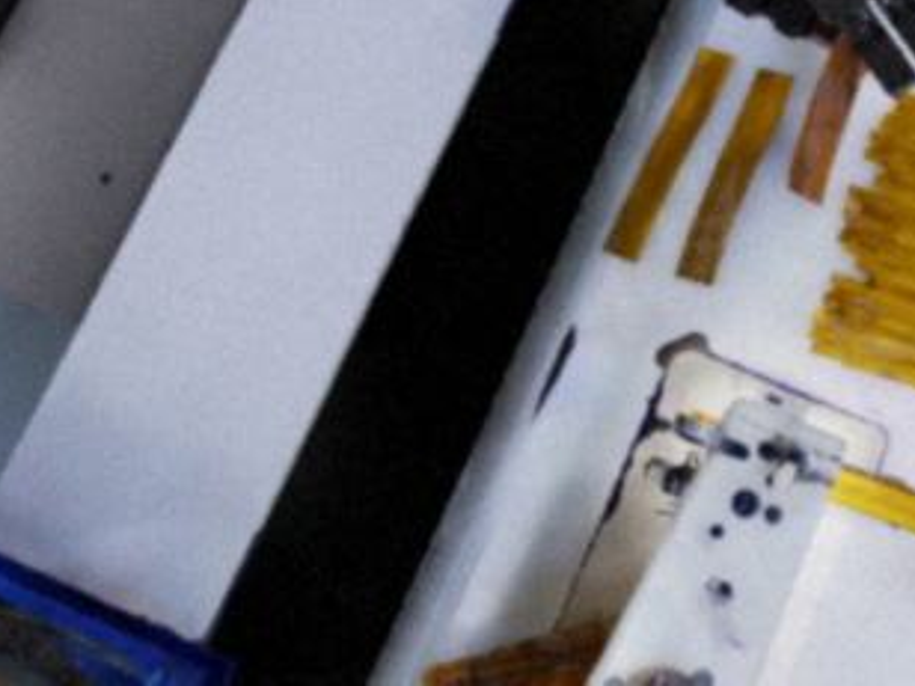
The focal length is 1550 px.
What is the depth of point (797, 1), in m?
1.155
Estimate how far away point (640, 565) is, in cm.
123.8
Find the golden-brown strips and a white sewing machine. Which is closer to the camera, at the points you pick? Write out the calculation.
Golden-brown strips: pixel (889, 343), depth ≈ 126.5 cm
White sewing machine: pixel (735, 550), depth ≈ 100.9 cm
Depths: 100.9 < 126.5
Closer: white sewing machine
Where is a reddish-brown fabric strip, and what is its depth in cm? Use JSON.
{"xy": [809, 170], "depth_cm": 124.6}
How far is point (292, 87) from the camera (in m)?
1.638
